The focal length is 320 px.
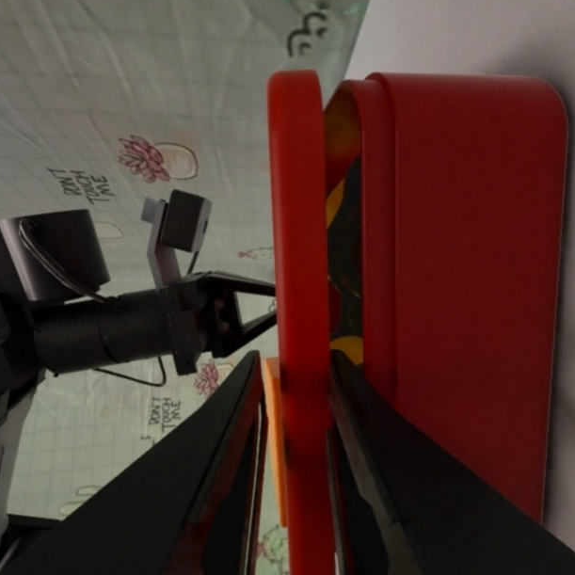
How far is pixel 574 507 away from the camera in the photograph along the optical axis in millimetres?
92

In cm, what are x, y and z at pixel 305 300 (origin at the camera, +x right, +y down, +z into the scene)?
(0.5, 0.3, 8.3)

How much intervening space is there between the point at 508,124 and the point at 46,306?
0.311 meters

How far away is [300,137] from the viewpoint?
7.7 centimetres

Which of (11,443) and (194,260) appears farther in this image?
(194,260)

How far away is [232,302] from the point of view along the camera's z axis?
0.882 ft

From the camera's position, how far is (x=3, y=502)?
0.300 meters

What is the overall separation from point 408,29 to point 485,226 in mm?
138

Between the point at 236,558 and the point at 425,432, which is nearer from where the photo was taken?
the point at 236,558

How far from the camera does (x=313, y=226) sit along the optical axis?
0.263ft

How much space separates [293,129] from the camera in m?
0.077

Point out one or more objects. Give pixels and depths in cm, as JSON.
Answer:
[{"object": "red case lid", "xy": [311, 318], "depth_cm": 8.3}]

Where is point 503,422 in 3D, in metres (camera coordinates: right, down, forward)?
(0.063, 0.039, 0.094)

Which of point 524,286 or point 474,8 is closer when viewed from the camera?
point 524,286

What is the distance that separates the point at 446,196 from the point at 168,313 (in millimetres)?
188

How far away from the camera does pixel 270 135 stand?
3.12 inches

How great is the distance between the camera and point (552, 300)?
0.300ft

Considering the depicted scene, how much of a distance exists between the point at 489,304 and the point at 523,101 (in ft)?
0.179
